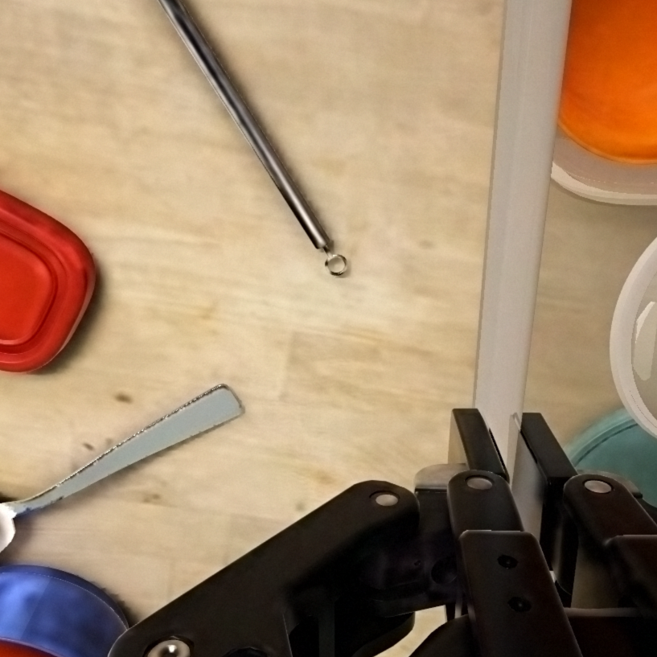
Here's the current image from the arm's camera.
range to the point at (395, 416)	28.7 centimeters
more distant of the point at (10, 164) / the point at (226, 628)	the point at (10, 164)
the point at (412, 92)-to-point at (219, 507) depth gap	8.1 centimeters
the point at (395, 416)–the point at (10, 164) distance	17.9 centimeters
